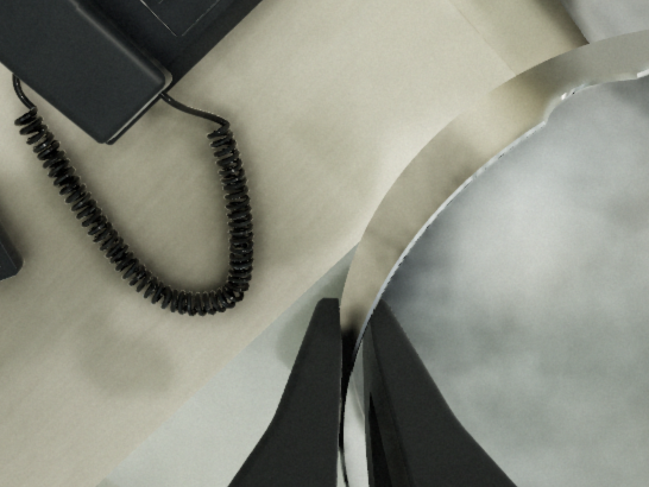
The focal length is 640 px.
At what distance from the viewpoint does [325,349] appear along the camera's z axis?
3.50 inches

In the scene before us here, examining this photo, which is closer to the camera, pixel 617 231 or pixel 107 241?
pixel 617 231

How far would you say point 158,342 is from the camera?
400 millimetres

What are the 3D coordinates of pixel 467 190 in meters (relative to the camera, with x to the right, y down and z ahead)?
(0.025, -0.009, 0.111)

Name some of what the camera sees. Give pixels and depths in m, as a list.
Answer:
- black telephone (17, 31): 0.268 m

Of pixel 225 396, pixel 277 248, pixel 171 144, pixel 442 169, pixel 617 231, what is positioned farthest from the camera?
pixel 225 396

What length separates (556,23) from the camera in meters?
0.37

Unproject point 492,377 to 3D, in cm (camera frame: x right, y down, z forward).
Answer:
(3.3, 2.6, 12.5)

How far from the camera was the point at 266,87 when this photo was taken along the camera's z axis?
33.9 cm

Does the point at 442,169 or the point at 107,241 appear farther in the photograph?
the point at 107,241

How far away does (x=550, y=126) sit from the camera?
0.349ft

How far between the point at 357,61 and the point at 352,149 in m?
0.05

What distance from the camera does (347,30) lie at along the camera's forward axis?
12.93 inches

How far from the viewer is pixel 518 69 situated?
1.254 ft

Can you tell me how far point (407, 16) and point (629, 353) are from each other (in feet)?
0.81

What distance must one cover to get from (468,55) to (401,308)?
0.821 ft

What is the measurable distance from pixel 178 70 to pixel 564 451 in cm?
25.1

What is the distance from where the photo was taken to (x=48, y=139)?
33.6 centimetres
